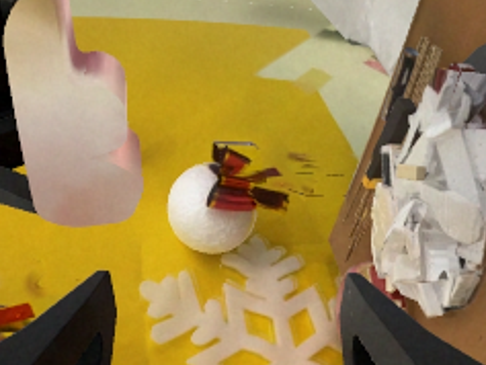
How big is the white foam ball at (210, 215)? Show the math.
Real size ≈ 9.5 cm
Edge pixels: (178, 178), (237, 245)
Size in the image = √((237 - 178)² + (245 - 178)²) = 89 px
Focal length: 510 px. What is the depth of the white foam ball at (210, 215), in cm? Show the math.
Distance = focal length × real size / size in the image = 510 × 9.5 / 89 = 54.4 cm
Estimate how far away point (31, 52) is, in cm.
10.2
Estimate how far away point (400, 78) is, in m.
0.41
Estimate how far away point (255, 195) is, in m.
0.53
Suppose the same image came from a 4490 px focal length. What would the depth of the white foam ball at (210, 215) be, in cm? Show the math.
Distance = focal length × real size / size in the image = 4490 × 9.5 / 89 = 479.3 cm
